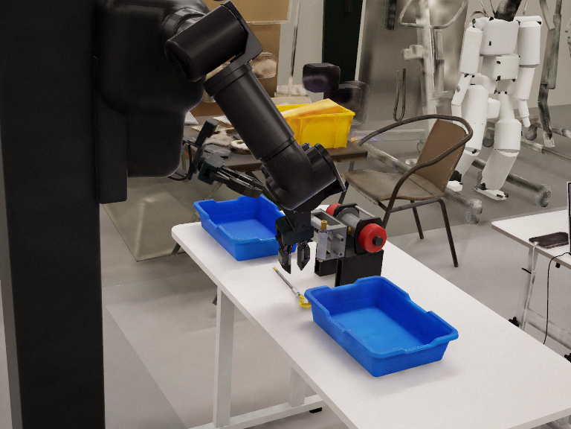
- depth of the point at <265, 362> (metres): 3.05
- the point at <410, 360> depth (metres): 1.68
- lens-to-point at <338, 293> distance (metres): 1.90
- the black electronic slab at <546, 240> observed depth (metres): 2.59
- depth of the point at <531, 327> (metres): 3.45
